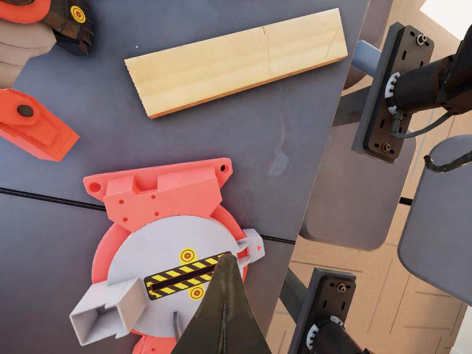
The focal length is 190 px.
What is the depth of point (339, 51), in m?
0.26
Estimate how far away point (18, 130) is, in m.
0.15
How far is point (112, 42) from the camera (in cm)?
20.9
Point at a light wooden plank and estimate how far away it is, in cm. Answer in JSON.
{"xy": [252, 48], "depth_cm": 23.1}
